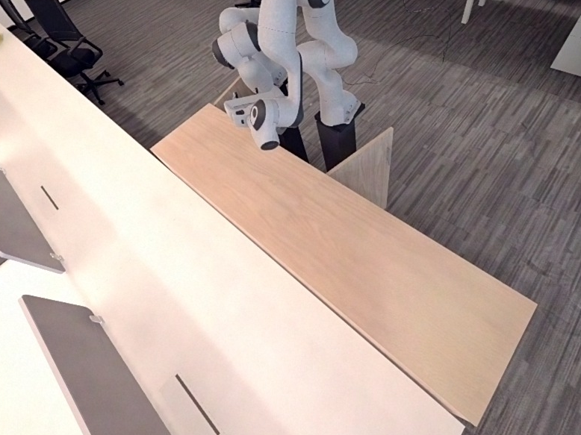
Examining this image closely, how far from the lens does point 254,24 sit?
3.555ft

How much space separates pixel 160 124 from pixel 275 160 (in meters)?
2.28

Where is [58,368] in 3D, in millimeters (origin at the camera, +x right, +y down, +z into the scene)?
(-685, 450, 1002)

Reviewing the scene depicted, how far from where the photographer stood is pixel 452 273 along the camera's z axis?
967 millimetres

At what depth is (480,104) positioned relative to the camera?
231.0cm

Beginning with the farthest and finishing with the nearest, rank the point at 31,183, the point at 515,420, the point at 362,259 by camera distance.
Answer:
1. the point at 31,183
2. the point at 515,420
3. the point at 362,259

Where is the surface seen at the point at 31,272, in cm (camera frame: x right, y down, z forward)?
(-125.7, 26.2, 162.6)

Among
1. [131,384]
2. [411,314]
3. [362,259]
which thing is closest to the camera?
[411,314]

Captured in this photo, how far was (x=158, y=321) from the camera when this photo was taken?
133.4 cm

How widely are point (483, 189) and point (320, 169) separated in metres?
1.26

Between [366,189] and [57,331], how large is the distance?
1.45 metres

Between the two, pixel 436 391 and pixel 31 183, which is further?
pixel 31 183

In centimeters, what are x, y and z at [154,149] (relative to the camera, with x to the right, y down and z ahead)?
(-70.5, -37.0, 162.2)

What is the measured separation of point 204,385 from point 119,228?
3.010ft

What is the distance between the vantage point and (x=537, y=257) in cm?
168.6

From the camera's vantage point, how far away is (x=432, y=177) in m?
2.11

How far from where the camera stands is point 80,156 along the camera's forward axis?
1980 mm

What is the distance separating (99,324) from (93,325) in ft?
0.14

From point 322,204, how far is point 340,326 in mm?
485

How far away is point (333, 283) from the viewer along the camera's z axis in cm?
106.0

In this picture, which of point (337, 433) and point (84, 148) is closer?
point (337, 433)

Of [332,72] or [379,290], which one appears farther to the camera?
[332,72]

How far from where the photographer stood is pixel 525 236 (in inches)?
69.23
